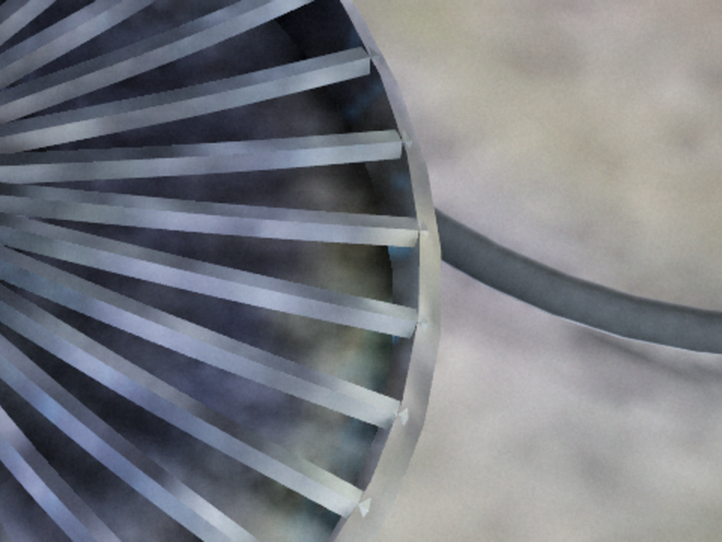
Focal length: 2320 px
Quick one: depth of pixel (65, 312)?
~38 cm
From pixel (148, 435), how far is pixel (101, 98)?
~7 cm
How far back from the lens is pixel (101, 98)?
~40 cm
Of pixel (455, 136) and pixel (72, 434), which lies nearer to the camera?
pixel (72, 434)
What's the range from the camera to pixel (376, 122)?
~40 cm
